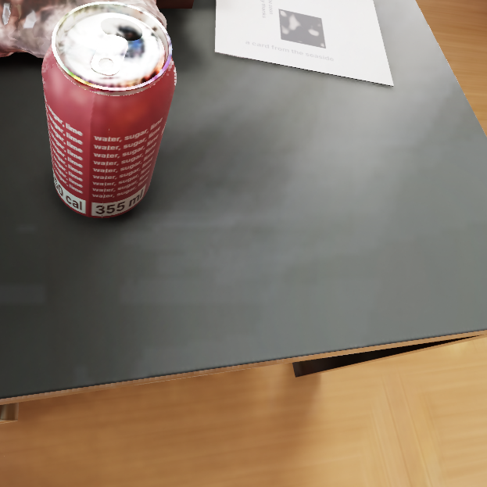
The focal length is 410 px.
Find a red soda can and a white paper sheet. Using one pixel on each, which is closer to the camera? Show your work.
Red soda can: pixel (93, 98), depth ≈ 18.3 cm
White paper sheet: pixel (251, 20), depth ≈ 40.9 cm
Depths: 18.3 < 40.9
Closer: red soda can
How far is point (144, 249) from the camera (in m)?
0.278
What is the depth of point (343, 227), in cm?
32.5
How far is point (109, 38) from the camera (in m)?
0.193
